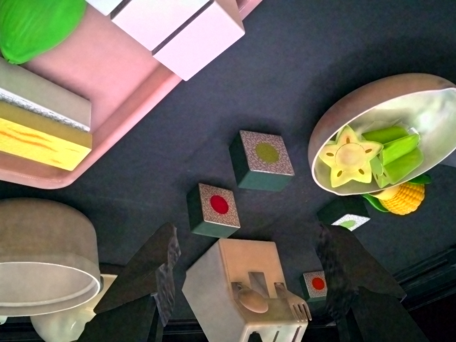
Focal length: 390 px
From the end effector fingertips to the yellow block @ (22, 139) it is 0.14 m.
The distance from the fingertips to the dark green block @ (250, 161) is 0.14 m.
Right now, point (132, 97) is 0.14 m from the gripper tips.
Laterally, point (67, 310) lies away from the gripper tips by 0.17 m left.
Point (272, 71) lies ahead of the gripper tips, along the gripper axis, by 0.14 m.
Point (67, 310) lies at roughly 0.39 m from the camera.
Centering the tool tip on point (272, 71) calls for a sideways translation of 0.02 m right.
